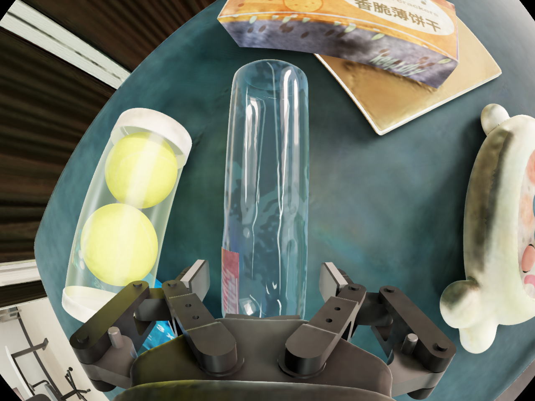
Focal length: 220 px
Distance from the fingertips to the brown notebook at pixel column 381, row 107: 159 millimetres.
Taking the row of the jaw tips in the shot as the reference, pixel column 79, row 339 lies below it.
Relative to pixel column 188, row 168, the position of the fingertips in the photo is lower.
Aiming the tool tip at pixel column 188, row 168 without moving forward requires 73 millimetres to the left and 76 millimetres up.
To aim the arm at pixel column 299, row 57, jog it 32 millimetres to the right and 184 millimetres up.
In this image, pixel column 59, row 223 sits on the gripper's left.
